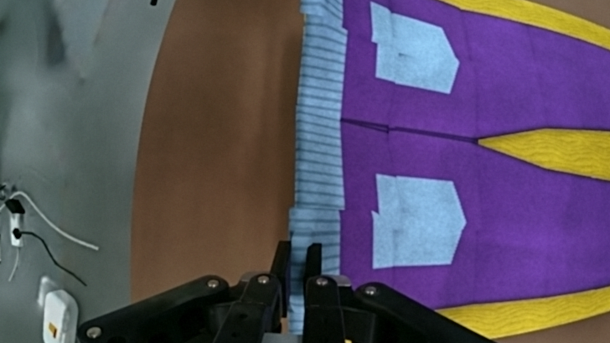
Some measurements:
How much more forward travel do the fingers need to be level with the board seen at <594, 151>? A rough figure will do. 5 in
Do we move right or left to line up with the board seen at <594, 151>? right
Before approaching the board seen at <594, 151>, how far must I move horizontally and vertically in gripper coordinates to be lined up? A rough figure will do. right: 12 in / up: 2 in
